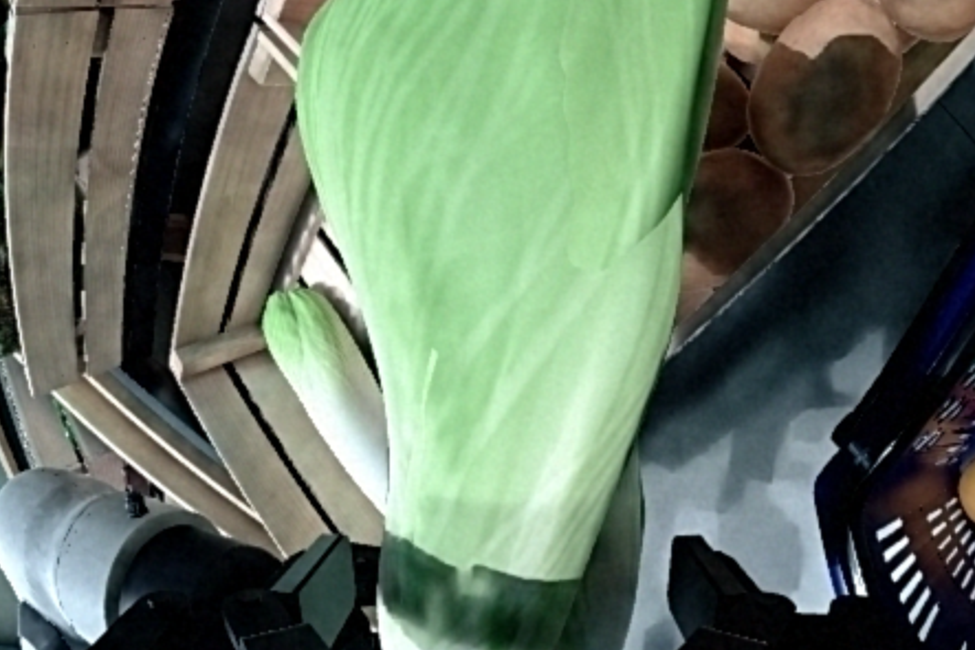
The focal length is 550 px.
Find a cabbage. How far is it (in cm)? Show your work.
Position in the image: (318, 327)
Opposite edges: (310, 415), (372, 377)
Span in pixels = sqrt((372 - 310)**2 + (415 - 377)**2) = 73 px
True span ~ 7.3 cm
Depth = focal length * true span / span in pixels = 550 * 7.3 / 73 = 55.0 cm
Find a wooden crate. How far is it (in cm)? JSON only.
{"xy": [42, 117], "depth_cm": 26.9}
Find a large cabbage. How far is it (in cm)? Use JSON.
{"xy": [533, 47], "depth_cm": 8.5}
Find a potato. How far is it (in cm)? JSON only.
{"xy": [857, 67], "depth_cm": 15.6}
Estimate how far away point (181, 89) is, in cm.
35.6
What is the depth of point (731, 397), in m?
0.732
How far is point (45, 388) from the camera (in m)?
0.470
